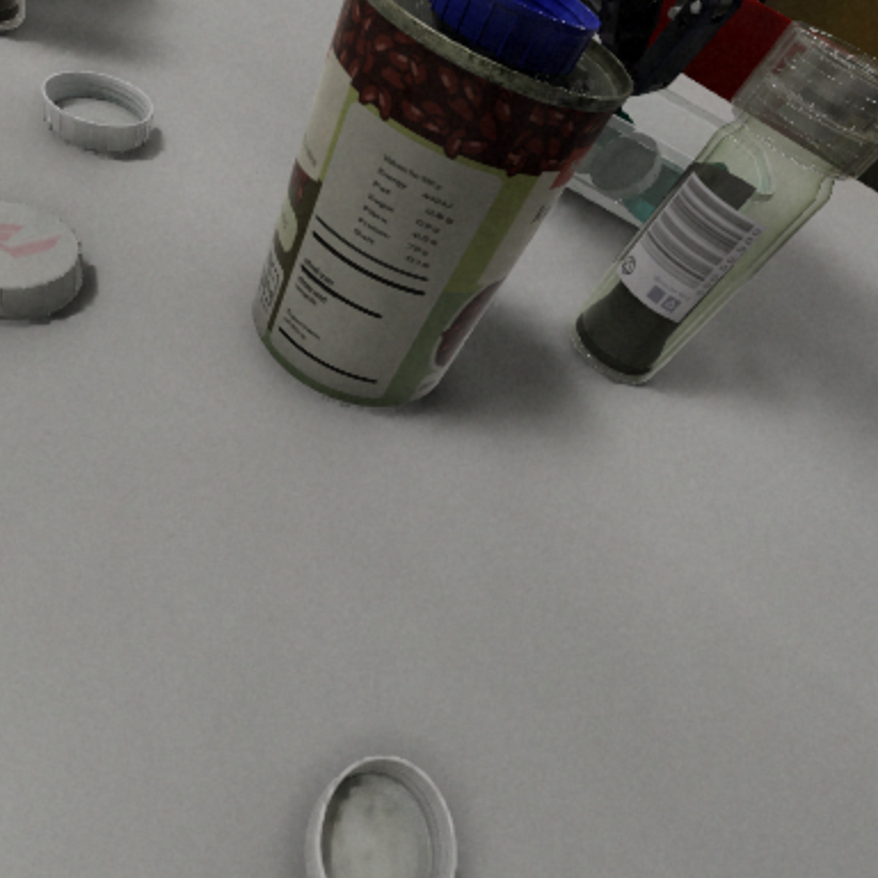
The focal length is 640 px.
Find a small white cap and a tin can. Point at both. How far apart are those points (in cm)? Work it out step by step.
Small white cap: at (371, 815), depth ≈ 12.8 cm
Tin can: at (362, 227), depth ≈ 16.1 cm
Offset in the image plane ≈ 12.5 cm
Depth offset = 16.1 − 12.8 = 3.3 cm
Straight-line distance = √(offset in the image plane² + depth offset²) = √(12.5² + 3.3²) = 12.9 cm
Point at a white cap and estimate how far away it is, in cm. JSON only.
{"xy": [14, 243], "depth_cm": 18.3}
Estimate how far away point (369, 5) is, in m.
0.138
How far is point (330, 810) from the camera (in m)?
0.126
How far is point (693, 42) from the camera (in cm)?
30.7
